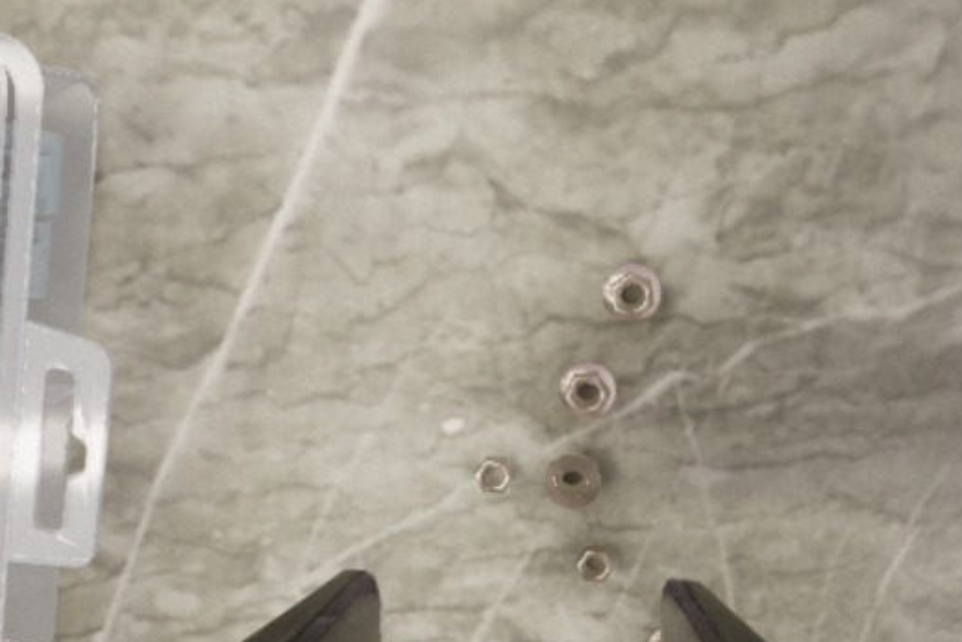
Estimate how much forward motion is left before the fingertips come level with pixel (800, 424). about 5.1 cm
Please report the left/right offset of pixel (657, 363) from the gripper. right by 2.6 cm
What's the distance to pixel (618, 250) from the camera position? about 18.7 cm
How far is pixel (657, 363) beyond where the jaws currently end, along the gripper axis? about 5.8 cm
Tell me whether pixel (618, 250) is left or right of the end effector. right
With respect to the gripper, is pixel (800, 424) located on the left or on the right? right
